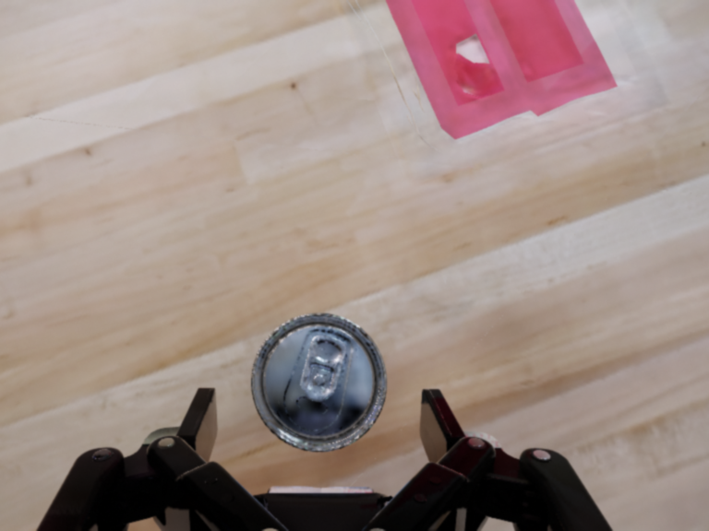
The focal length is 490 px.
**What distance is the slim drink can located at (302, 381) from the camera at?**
~185 mm

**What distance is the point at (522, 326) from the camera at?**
~335 mm

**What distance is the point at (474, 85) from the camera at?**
~359 mm

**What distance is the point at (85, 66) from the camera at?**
~338 mm

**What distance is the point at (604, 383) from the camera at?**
~333 mm

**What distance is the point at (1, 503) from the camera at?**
~284 mm

